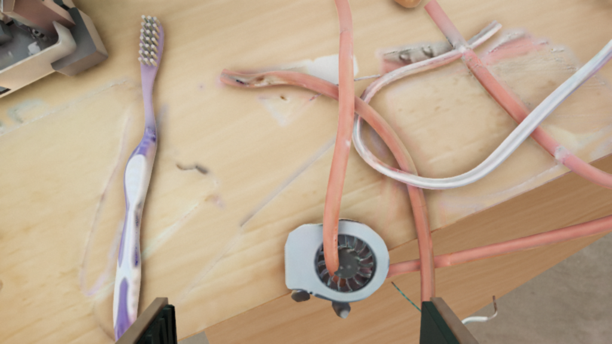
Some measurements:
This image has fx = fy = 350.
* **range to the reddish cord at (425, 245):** 7.8 inches
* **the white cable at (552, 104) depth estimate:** 6.8 inches
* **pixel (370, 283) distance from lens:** 7.6 inches
